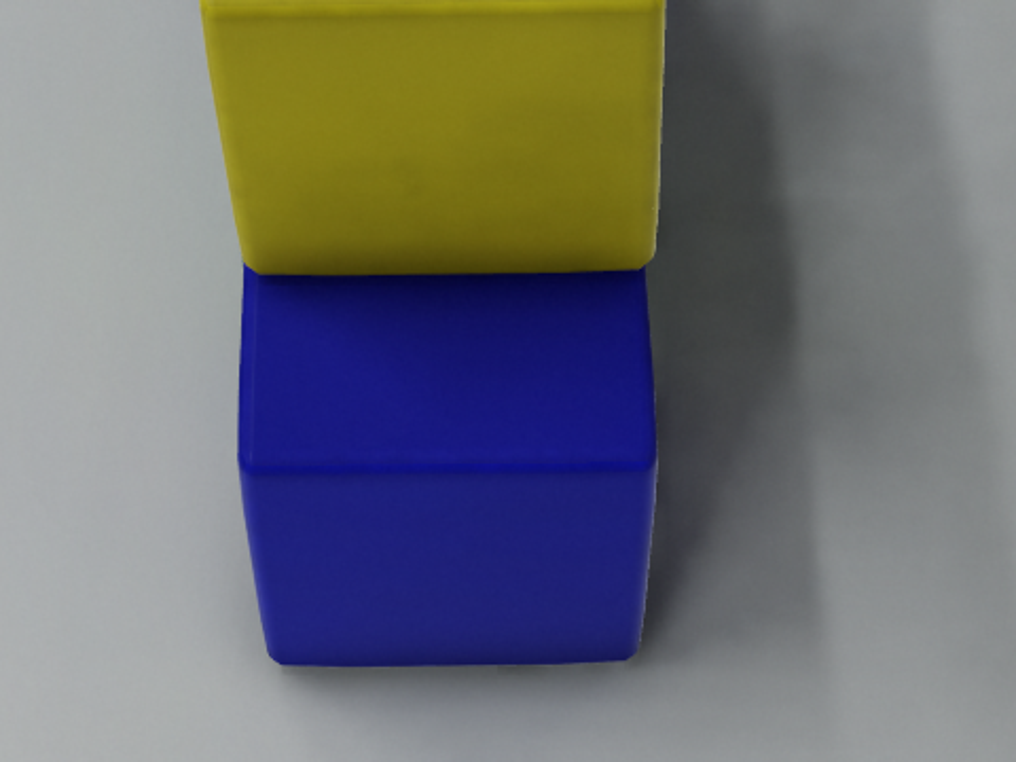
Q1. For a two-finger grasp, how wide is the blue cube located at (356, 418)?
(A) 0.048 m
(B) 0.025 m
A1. (A) 0.048 m

